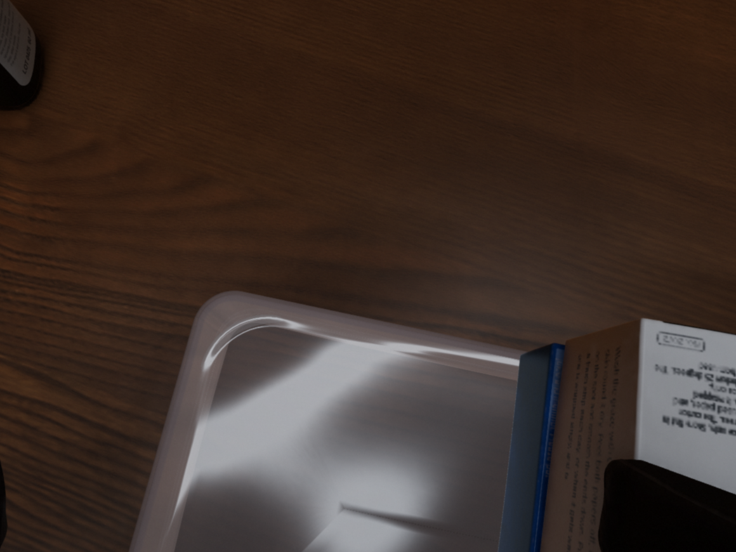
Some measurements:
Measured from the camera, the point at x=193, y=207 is 27.3 centimeters away.
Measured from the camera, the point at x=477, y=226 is 28.3 centimeters away.
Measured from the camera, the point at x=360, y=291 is 26.9 centimeters away.
